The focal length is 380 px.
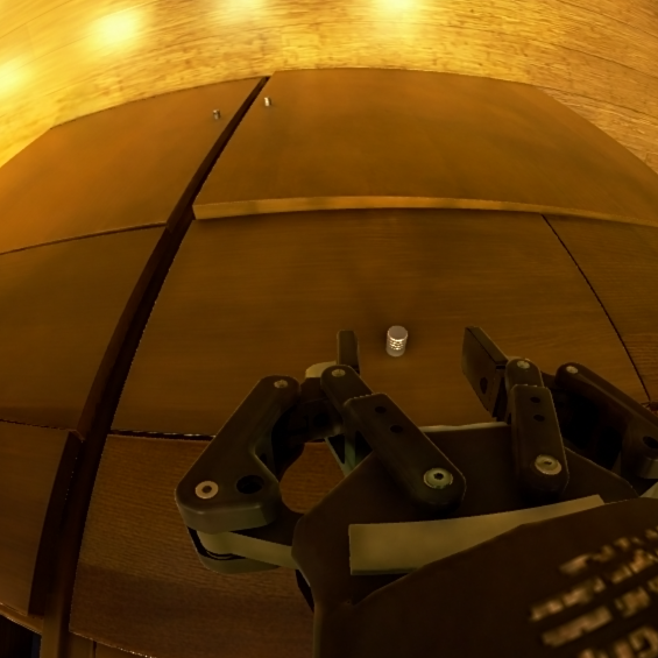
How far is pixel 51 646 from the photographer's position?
0.386 ft

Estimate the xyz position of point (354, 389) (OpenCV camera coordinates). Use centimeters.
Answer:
(0.8, 1.8, 11.0)

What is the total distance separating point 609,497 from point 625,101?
1348 millimetres

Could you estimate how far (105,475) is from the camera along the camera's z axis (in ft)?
0.58

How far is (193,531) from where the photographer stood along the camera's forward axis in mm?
78

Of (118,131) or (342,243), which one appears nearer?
(342,243)

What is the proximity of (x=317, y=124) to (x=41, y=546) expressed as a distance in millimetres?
544

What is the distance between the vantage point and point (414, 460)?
75 millimetres

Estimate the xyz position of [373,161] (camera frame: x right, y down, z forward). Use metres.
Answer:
(0.049, -0.182, 0.384)

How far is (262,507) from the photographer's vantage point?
2.78 inches

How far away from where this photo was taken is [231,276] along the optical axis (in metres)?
0.28

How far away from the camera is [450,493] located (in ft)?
0.22

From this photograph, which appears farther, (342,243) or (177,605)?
(342,243)

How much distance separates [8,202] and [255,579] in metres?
0.70

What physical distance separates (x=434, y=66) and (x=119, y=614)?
1.13 metres

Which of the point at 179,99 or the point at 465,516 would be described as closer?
the point at 465,516

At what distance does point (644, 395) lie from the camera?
0.19 metres
